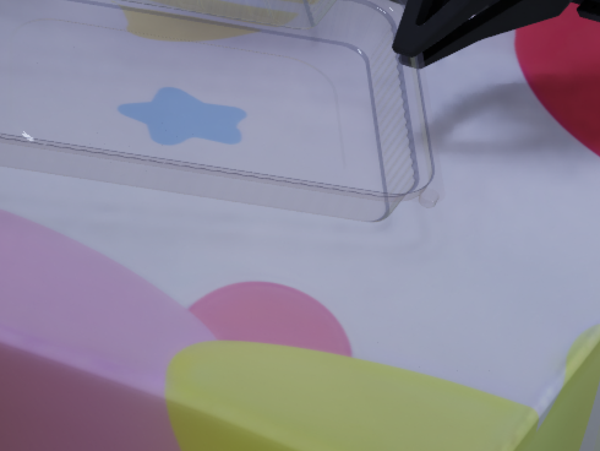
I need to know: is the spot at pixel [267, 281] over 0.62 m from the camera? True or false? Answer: true
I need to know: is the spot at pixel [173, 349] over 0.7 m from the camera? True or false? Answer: true
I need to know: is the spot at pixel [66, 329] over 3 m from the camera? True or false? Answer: false
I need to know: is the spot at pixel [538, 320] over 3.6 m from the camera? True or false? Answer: false
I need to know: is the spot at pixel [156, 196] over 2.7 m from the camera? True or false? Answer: false
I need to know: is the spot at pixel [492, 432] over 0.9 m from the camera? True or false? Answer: true
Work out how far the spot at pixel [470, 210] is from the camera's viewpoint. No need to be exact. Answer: 1.6 m
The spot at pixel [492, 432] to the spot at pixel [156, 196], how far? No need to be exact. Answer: 0.2 m
